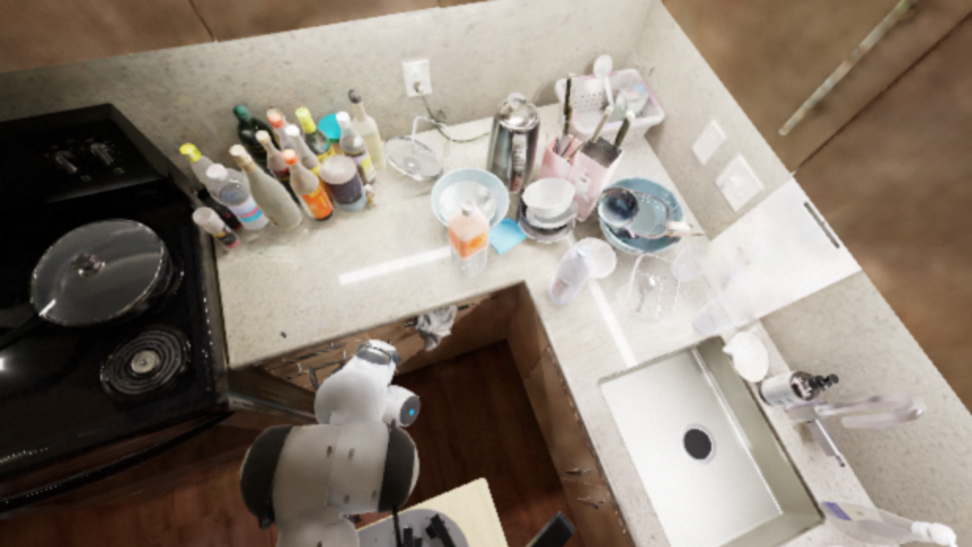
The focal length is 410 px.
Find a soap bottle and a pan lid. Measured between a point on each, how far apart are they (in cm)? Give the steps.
Soap bottle: pixel (779, 393), depth ≈ 103.1 cm
Pan lid: pixel (110, 286), depth ≈ 91.5 cm
Gap in the image plane ≈ 160.6 cm
Depth gap = 103.1 - 91.5 = 11.6 cm
Distance = √(gap in the image plane² + depth gap²) = √(160.6² + 11.6²) = 161.0 cm
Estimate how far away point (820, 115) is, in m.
0.572
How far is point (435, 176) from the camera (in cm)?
124.1
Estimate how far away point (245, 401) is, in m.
1.049
